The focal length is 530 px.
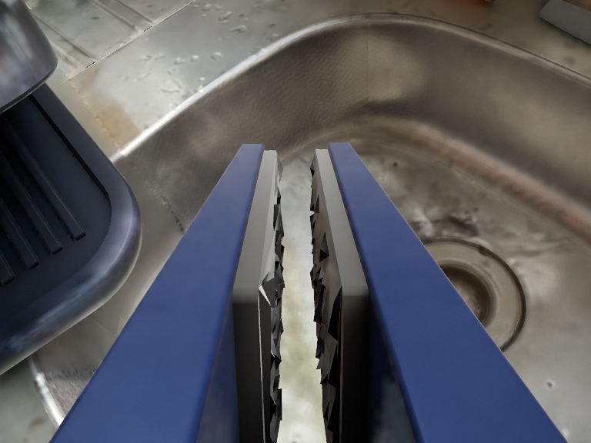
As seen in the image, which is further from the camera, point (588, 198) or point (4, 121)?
point (588, 198)

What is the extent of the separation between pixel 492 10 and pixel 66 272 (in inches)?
12.51

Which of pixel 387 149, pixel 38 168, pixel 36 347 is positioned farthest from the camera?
pixel 387 149

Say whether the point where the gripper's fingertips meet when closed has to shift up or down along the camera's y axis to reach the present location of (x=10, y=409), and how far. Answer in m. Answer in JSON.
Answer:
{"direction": "down", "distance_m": 0.085}

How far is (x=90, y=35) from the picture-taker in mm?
403

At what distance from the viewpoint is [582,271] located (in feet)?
1.191

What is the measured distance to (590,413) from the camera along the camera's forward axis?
1.027ft

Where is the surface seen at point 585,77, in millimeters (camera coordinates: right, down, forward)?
(175, -87, 322)

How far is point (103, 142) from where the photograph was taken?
332 mm

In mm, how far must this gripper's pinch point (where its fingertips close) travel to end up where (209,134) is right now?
291

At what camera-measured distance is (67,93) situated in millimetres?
362

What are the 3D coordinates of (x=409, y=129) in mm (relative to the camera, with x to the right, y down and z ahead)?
(93, -75, 436)

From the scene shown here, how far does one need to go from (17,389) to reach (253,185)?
9.22 inches

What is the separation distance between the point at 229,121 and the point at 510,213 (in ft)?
0.709

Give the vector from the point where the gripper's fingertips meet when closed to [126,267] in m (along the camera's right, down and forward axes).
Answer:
(-0.079, 0.021, 0.156)

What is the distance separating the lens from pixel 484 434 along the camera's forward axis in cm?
2.5

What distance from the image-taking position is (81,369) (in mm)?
298

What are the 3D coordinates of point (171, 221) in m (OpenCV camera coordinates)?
(-0.090, 0.000, 0.384)

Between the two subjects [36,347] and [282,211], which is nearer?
[36,347]

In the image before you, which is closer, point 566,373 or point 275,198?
point 275,198

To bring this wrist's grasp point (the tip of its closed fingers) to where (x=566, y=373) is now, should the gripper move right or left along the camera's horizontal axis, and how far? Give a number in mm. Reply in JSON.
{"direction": "right", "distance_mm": 167}

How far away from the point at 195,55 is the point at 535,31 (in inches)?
8.99

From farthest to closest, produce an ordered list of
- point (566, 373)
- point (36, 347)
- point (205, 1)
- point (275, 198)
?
point (205, 1) → point (566, 373) → point (36, 347) → point (275, 198)

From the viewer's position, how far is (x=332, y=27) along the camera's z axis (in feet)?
1.244

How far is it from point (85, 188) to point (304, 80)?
0.194 metres

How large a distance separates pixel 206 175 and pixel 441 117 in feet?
0.612

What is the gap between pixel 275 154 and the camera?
83mm
